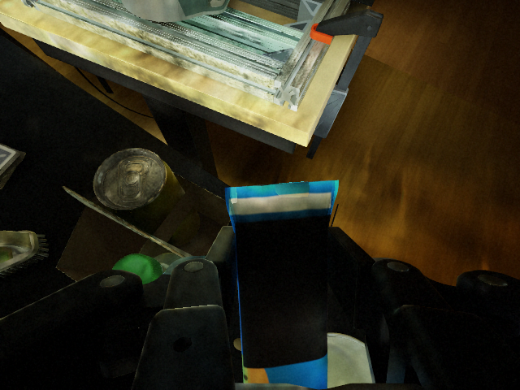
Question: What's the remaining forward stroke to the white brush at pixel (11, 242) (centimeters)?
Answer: Roughly 13.7 cm.

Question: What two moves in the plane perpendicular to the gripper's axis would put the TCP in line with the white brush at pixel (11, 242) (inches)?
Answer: Shift 10.9 in left and 2.2 in down.

